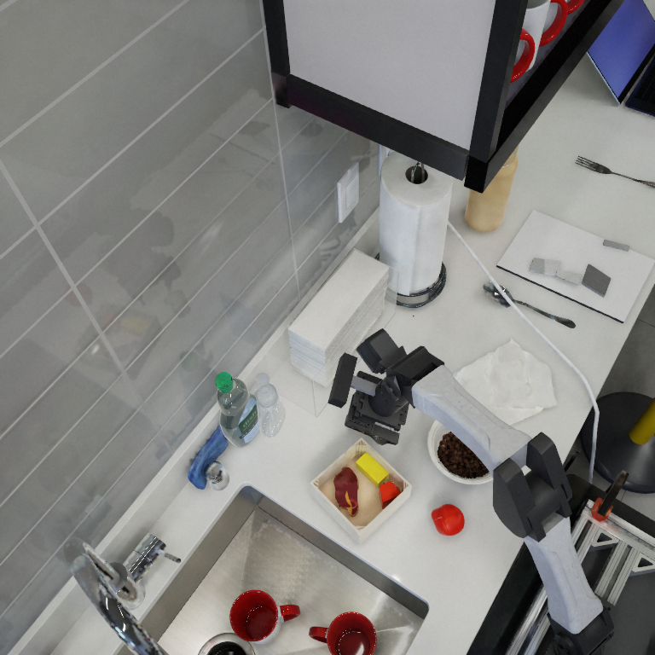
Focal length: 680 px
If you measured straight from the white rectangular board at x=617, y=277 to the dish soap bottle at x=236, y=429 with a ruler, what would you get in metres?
0.9
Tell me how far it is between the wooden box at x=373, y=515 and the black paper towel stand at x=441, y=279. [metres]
0.5
